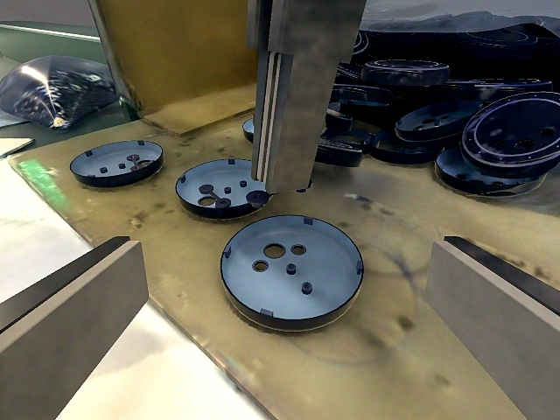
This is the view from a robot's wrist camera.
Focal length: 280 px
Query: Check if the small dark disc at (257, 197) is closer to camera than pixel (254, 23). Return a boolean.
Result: false
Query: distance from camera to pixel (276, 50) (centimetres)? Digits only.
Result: 8
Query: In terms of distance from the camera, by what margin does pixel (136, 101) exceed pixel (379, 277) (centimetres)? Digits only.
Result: 20
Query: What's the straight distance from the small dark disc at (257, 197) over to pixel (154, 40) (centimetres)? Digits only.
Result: 31
